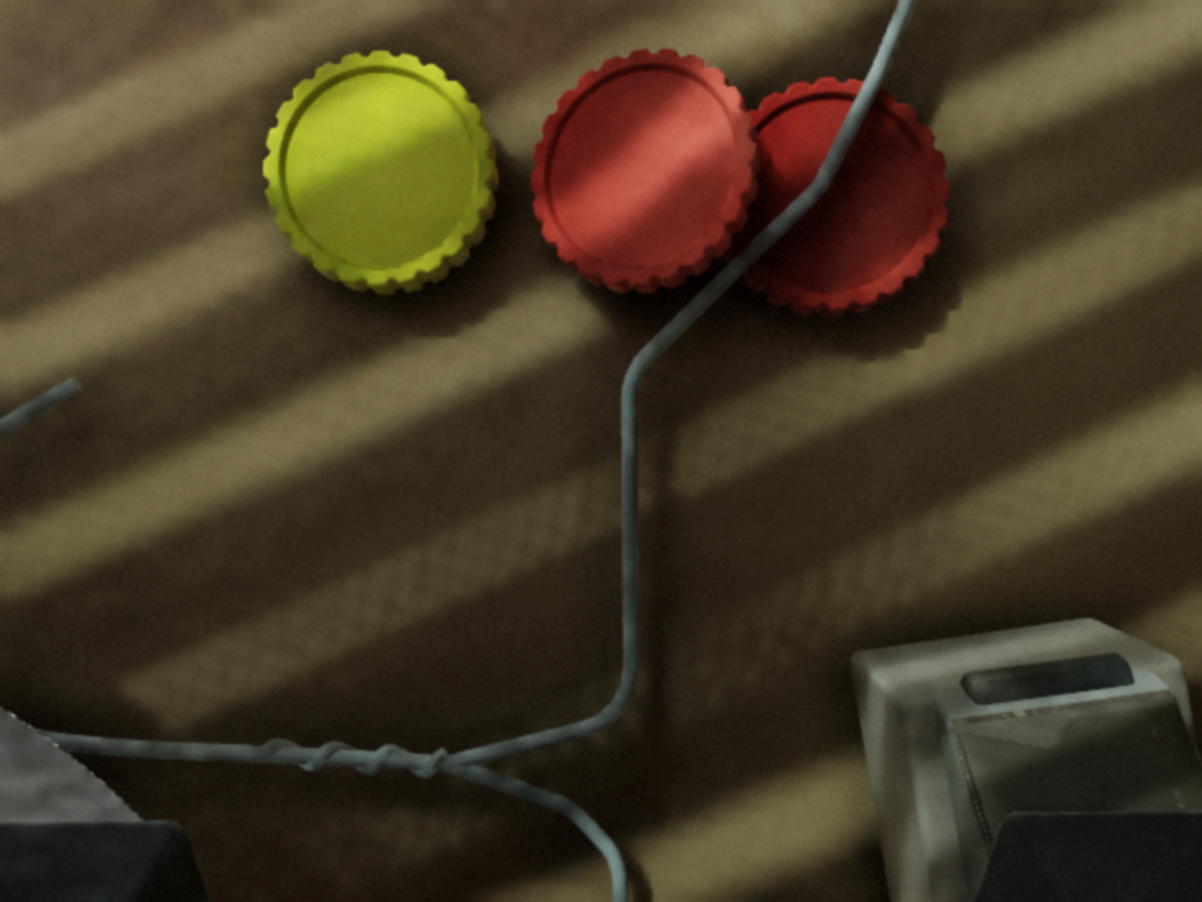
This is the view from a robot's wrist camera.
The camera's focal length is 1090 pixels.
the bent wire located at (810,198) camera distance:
15.2 cm.
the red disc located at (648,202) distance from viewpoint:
15.1 cm.
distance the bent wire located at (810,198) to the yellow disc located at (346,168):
6.5 cm.
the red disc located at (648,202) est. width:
3.3 cm.
